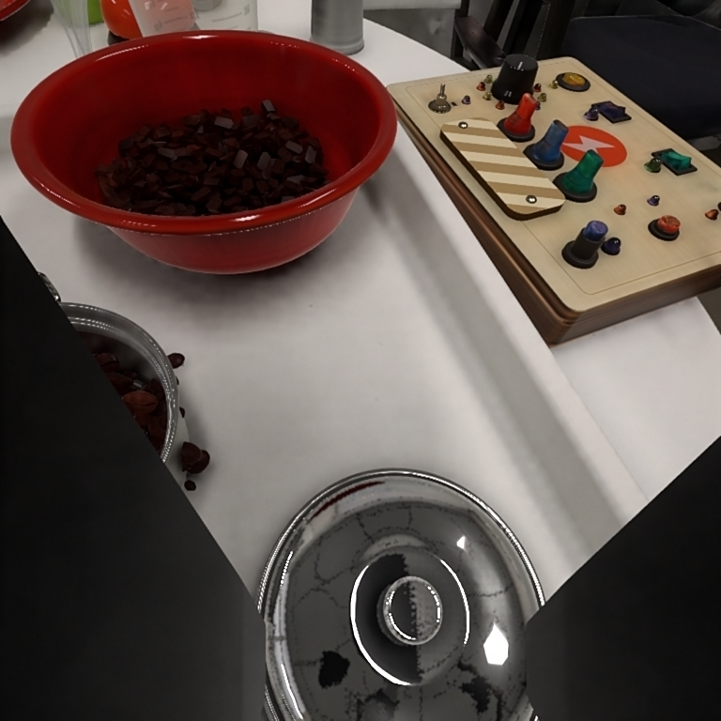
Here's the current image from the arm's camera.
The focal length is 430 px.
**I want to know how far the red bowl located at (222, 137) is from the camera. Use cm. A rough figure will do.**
Roughly 26 centimetres.

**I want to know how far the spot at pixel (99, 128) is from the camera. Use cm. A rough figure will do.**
That's 22 centimetres.

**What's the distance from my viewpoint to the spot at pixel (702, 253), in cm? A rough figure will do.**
Depth: 21 centimetres.

